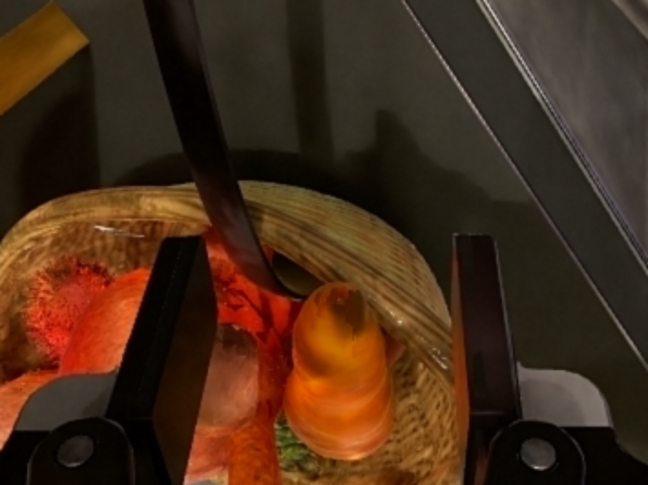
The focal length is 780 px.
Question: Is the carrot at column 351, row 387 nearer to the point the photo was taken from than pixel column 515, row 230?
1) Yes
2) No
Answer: 1) Yes

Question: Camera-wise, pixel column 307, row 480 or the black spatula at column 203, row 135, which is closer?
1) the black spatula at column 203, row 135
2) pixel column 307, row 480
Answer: 1) the black spatula at column 203, row 135

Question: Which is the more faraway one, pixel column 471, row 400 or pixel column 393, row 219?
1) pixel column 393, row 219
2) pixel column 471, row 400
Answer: 1) pixel column 393, row 219

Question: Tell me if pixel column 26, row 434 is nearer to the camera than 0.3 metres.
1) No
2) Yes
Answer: 2) Yes

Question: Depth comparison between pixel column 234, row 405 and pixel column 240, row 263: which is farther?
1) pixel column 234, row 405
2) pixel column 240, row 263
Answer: 2) pixel column 240, row 263

